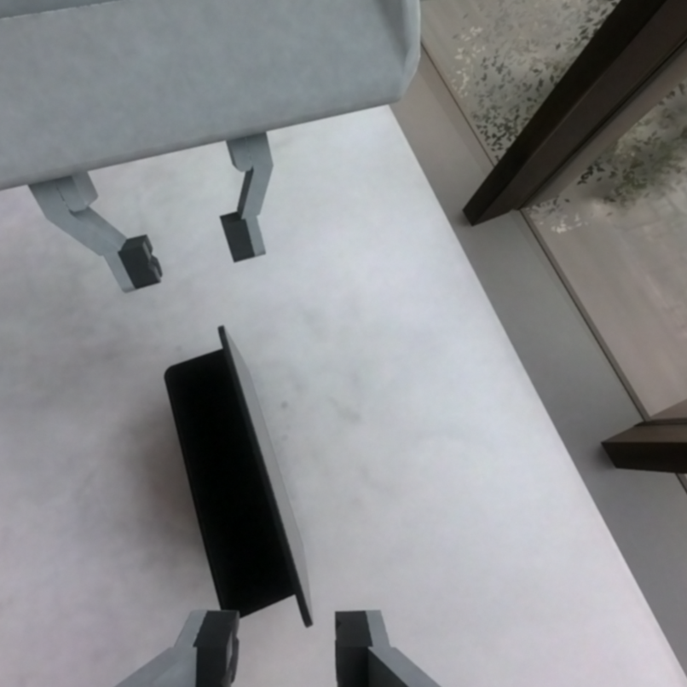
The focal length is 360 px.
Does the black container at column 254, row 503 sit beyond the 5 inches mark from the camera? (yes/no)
yes
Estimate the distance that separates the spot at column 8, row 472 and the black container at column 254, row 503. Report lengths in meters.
0.163 meters
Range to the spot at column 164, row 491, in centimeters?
24.0 centimeters
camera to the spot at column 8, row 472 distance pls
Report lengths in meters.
0.228 meters
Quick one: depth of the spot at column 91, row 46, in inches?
3.6 inches
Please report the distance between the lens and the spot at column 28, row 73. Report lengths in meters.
0.091 meters
